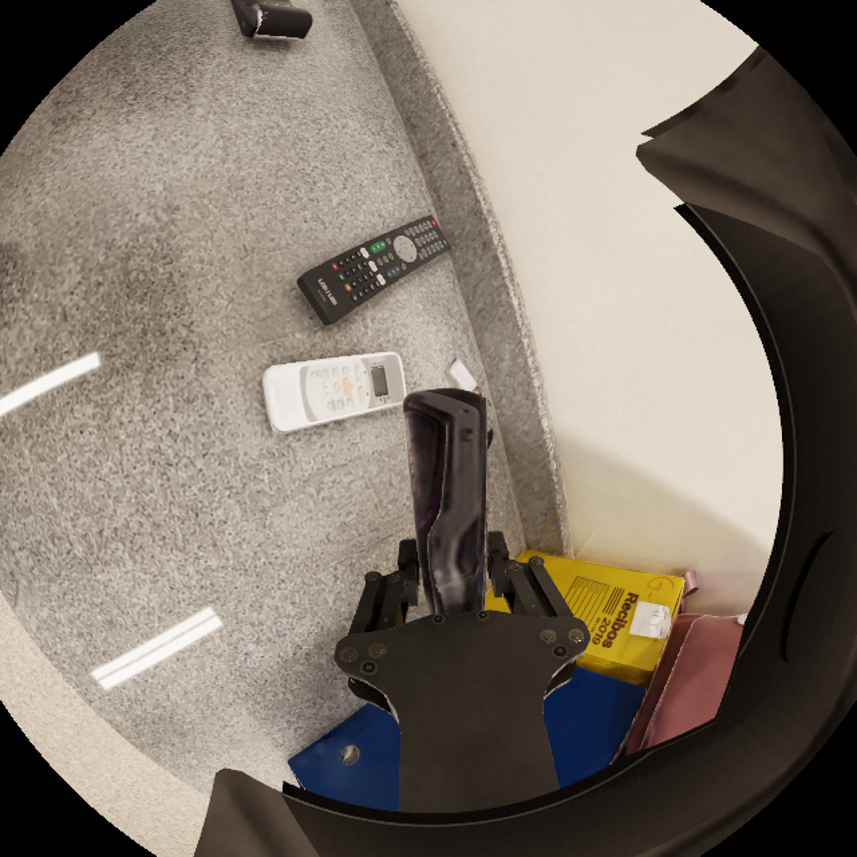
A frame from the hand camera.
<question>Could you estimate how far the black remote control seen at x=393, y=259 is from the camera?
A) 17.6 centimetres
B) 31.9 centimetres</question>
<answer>B</answer>
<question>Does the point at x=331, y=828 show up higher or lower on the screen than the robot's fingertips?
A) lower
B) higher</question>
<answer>A</answer>
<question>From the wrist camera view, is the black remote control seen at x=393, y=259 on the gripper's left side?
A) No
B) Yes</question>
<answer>B</answer>
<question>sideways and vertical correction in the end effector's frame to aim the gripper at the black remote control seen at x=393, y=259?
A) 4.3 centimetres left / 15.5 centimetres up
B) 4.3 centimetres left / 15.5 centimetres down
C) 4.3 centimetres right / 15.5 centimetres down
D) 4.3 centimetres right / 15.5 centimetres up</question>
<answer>A</answer>
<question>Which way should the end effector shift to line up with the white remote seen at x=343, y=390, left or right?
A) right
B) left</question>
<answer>B</answer>
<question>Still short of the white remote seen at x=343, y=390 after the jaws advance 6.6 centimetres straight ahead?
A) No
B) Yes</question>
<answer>B</answer>
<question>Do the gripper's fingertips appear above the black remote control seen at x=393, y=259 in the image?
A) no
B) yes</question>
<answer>A</answer>
